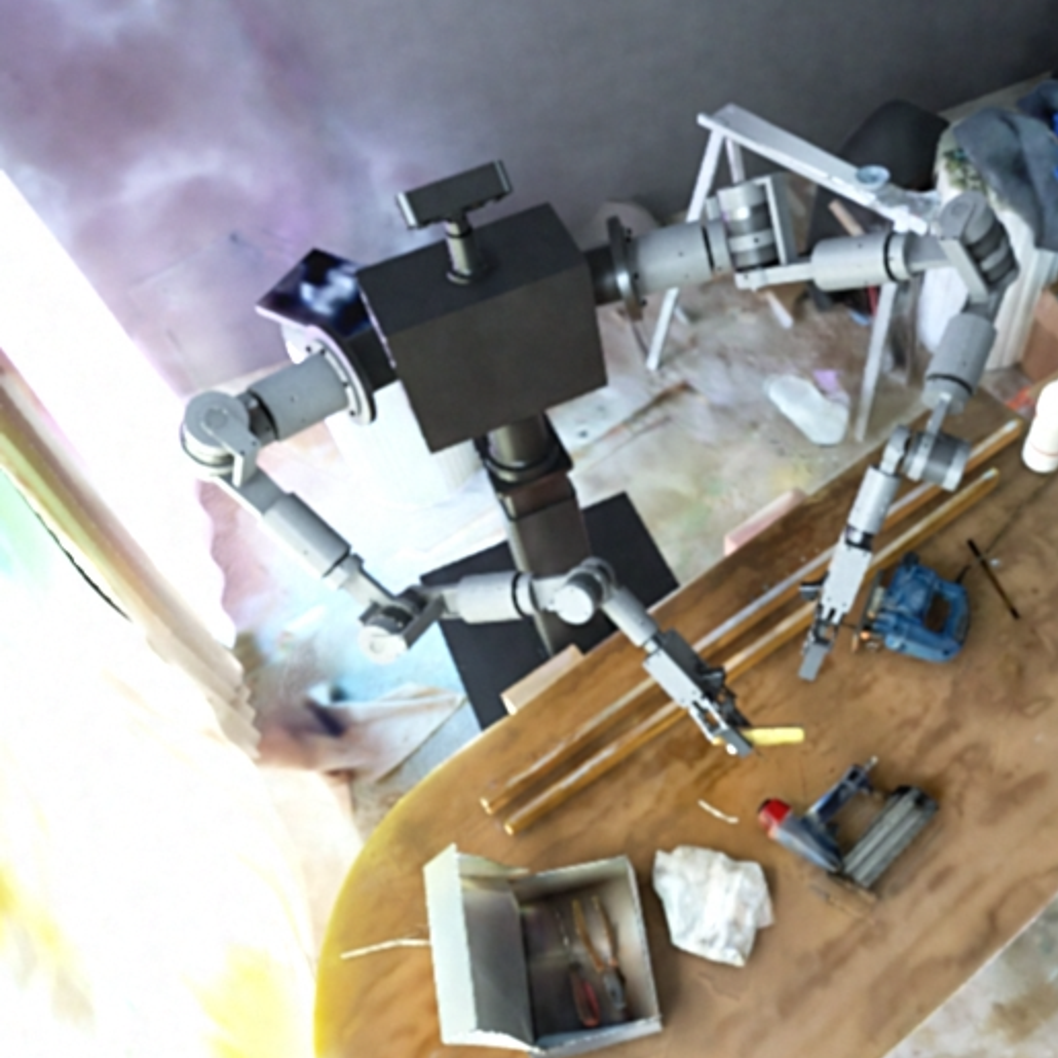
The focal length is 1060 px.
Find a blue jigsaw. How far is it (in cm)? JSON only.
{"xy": [915, 580], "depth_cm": 194.2}
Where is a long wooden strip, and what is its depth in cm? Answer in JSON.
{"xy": [520, 785], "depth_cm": 182.4}
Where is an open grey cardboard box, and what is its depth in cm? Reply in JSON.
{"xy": [483, 980], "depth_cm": 151.8}
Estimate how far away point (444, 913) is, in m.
1.47
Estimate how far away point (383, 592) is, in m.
1.61
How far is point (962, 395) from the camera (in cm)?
142.5
